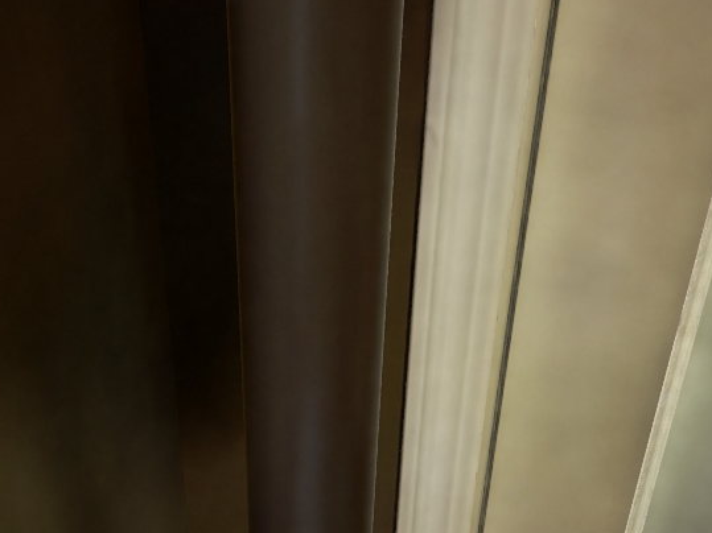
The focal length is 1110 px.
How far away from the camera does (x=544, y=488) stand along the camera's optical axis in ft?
2.697

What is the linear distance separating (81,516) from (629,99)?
1.373ft

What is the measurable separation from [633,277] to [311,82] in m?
0.604

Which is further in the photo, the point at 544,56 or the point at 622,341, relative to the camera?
the point at 622,341

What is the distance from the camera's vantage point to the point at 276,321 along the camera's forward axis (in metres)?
0.151

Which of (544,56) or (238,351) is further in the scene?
(238,351)

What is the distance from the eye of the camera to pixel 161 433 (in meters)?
0.834

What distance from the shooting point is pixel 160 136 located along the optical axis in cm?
72.6

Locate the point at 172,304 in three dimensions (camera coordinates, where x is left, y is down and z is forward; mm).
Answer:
(134, 27, 804)

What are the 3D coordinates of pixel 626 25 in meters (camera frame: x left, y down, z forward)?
(-0.146, -0.130, 0.619)

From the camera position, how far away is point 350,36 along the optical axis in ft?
0.418

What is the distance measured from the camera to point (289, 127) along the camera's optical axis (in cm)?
13.4

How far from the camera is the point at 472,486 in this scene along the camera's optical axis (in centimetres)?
83.1

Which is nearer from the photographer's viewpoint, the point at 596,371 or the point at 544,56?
the point at 544,56

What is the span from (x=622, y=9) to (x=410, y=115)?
0.136m

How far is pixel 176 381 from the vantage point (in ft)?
2.781

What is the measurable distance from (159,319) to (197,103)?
0.170 m
